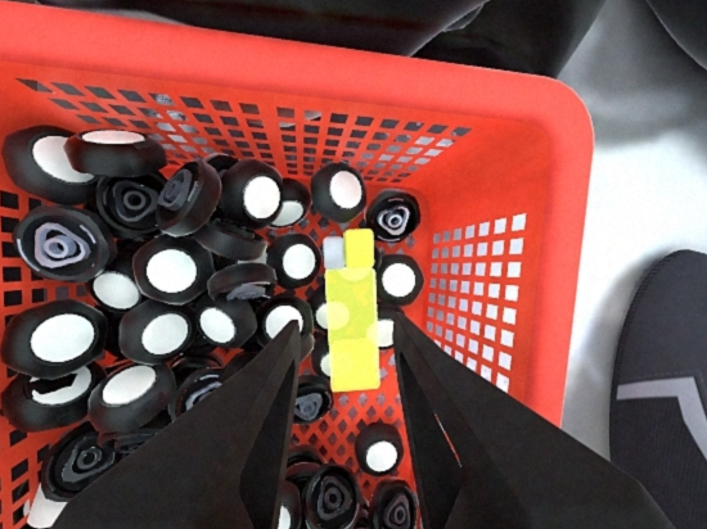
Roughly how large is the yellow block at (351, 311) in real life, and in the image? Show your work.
Real size ≈ 8.0 cm
Endpoints: (347, 229), (356, 390)
Size in the image = sqrt((356 - 347)^2 + (390 - 229)^2) = 161 px
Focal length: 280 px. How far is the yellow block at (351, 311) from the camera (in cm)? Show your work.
Distance from the camera = focal length * real size / size in the image = 280 * 8.0 / 161 = 13.9 cm
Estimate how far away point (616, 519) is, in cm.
3.5
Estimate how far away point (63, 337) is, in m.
0.11
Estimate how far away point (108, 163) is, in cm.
9.6
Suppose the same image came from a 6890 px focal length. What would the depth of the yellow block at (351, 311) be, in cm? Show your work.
Distance from the camera = focal length * real size / size in the image = 6890 * 8.0 / 161 = 342.4 cm
